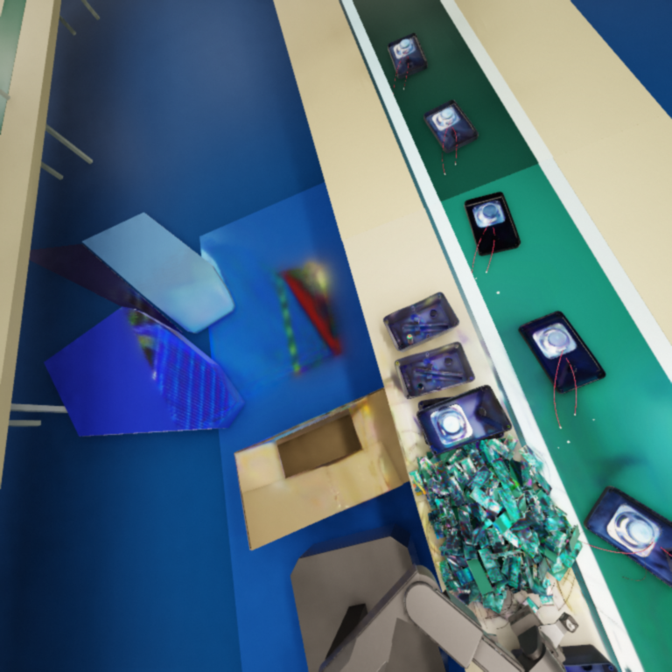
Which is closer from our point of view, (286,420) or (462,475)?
(462,475)

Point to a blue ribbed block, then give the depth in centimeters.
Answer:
[201,402], 209.5 centimeters

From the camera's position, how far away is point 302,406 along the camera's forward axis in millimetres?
2011

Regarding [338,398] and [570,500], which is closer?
[570,500]

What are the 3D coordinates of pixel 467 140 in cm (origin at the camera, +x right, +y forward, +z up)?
(56.0, 132.1, 83.2)

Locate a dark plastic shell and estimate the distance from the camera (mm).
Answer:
(417, 380), 1130 mm

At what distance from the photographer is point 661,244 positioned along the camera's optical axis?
1.029m

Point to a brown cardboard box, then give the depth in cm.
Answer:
(356, 439), 185.3 cm

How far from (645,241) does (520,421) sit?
0.744 m

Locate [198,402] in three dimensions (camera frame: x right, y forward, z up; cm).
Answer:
(-93.3, 210.3, -45.3)

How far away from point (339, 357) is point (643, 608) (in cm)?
155.2

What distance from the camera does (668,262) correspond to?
39.76 inches

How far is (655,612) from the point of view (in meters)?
0.810

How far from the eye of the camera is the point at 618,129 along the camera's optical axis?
3.840ft

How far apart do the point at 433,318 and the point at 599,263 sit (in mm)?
575

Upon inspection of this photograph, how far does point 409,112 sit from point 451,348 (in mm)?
1168

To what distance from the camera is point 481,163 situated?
1.296 m

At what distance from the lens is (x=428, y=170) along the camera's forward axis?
1.360 m

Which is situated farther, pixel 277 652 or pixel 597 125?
pixel 277 652

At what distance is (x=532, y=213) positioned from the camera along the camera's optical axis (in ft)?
3.870

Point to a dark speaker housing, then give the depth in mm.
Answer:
(610, 515), 868 mm
